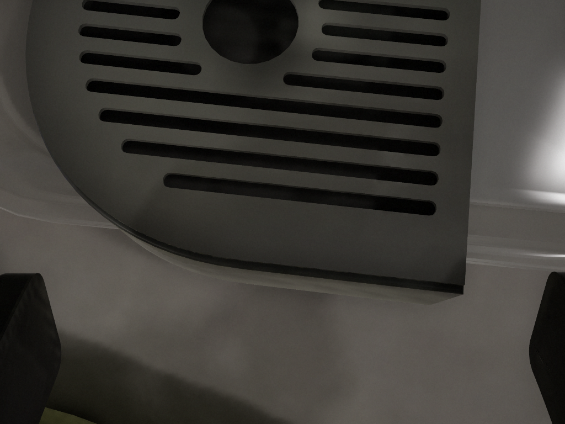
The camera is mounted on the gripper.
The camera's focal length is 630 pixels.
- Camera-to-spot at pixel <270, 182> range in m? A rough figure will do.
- Approx. 0.13 m
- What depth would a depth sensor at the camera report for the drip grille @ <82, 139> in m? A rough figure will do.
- Approx. 0.13 m
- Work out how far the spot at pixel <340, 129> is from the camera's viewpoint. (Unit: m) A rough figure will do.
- Approx. 0.13 m
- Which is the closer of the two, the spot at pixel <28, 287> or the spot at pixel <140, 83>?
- The spot at pixel <28, 287>
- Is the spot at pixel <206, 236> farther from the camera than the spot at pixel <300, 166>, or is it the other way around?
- The spot at pixel <300, 166>
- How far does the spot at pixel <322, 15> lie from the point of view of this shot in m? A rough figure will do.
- Approx. 0.14 m
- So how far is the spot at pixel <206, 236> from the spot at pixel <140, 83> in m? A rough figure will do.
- Approx. 0.04 m
